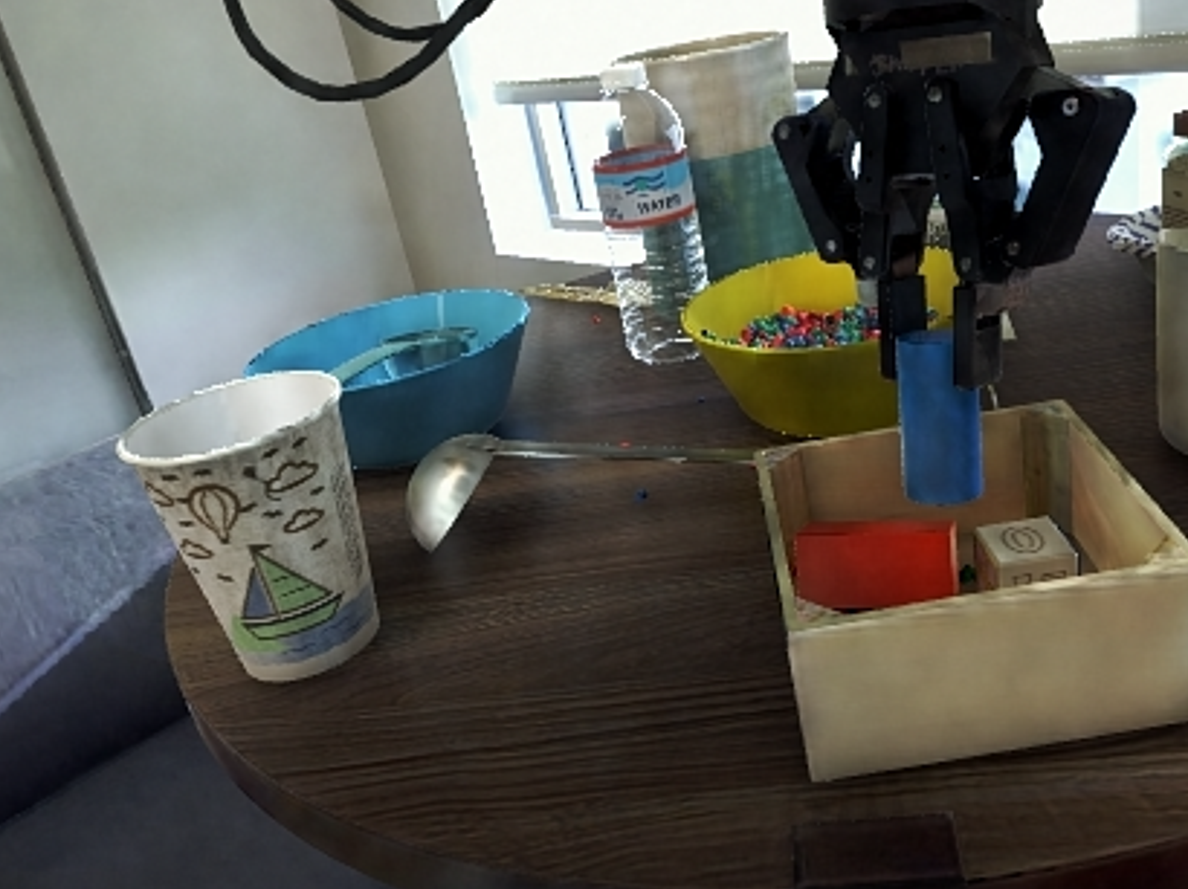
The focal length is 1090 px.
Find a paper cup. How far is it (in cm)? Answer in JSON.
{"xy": [256, 499], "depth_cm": 42.5}
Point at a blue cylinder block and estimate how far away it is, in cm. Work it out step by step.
Location: (925, 456)
Opposite edges: (934, 330), (944, 503)
Span in pixels = sqrt((944 - 934)^2 + (503 - 330)^2) = 173 px
Physical span ≈ 6.3 cm
Distance from the camera = focal length * physical span / span in pixels = 1090 * 6.3 / 173 = 39.7 cm
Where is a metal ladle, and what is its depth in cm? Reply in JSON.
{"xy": [424, 513], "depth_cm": 52.4}
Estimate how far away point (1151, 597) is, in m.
0.339
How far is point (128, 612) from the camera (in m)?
1.543
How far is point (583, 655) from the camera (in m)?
0.449
